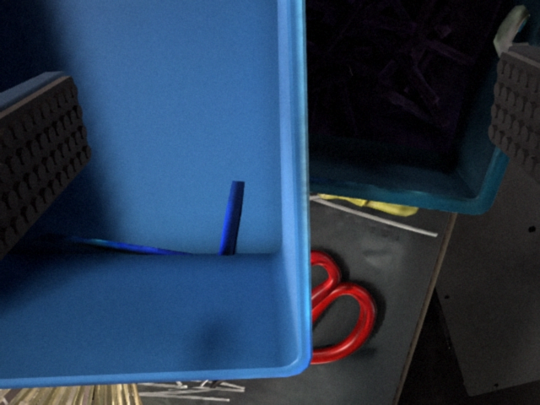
Q: Am I to the right of the red handled scissors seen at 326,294, meaning I should slide left?
A: No.
Q: by how far is the red handled scissors above or below the gripper axis in the wrist cam image
A: It's 21.7 cm down.
Q: Would the gripper still be short of the red handled scissors after advancing 40 cm in the direction it points?
A: No.
Q: How far does the hand need to go straight ahead to be even with point 238,404?
A: Close to 22.2 cm.
Q: how much the gripper must go left-right, up-down and front-back for touching point 171,241?
A: I'd say 4.8 cm to the left, 8.2 cm down and 6.1 cm forward.
Q: Is the fingertip distance to point 402,184 shorter than 40 cm?
A: Yes.
